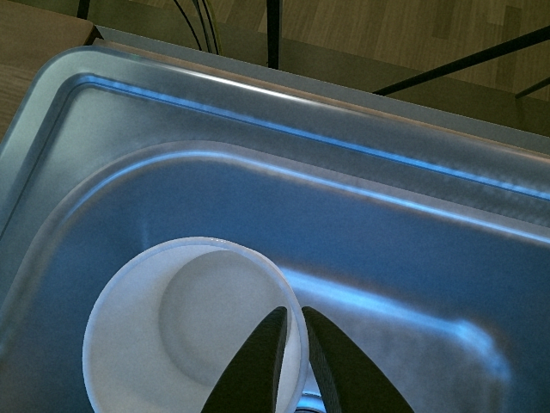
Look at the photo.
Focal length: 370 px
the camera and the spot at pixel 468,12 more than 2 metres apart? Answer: No.
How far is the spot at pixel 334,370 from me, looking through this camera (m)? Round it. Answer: 0.11
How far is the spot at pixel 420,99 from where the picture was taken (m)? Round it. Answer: 1.24
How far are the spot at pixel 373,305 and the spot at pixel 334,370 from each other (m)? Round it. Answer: 0.26
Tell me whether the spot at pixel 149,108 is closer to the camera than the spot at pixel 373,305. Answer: Yes.
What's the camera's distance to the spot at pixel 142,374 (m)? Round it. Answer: 0.17
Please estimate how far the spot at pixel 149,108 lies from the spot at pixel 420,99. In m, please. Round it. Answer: 1.22
